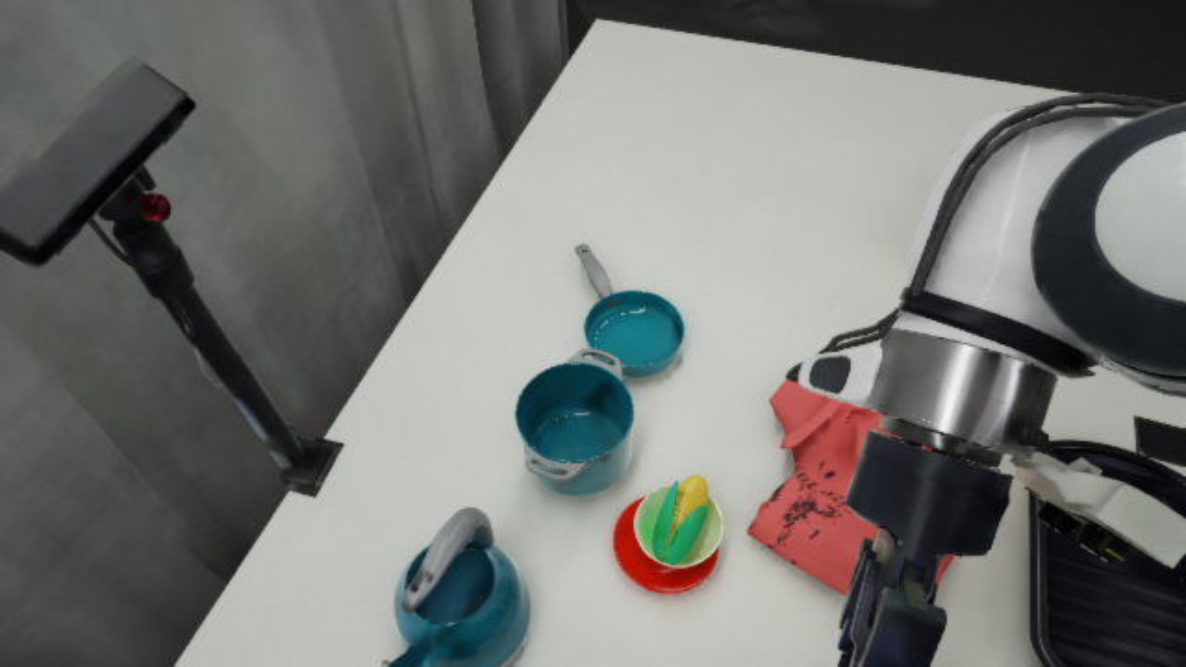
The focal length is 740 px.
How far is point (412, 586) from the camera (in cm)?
56.2
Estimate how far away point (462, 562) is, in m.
0.705
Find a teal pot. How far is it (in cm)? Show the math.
Position in the image: (575, 412)
Opposite edges: (564, 363), (591, 494)
Apparent size = √((591 − 564)² + (494 − 363)²) = 134 px
True size ≈ 13.2 cm
Distance from the camera = focal length × true size / apparent size = 740 × 13.2 / 134 = 72.9 cm
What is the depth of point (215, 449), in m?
0.823
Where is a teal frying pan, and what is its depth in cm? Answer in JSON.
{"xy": [632, 325], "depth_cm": 88.1}
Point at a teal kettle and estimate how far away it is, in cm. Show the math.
Position in the image: (466, 604)
Opposite edges: (396, 587), (528, 587)
Apparent size = 528 − 396 = 132 px
True size ≈ 11.4 cm
Distance from the camera = focal length × true size / apparent size = 740 × 11.4 / 132 = 63.9 cm
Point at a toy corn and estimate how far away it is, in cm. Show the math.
Position in the image: (679, 540)
Opposite edges: (659, 561), (702, 476)
Apparent size = √((702 − 659)² + (561 − 476)²) = 95 px
True size ≈ 8.5 cm
Distance from the camera = focal length × true size / apparent size = 740 × 8.5 / 95 = 66.2 cm
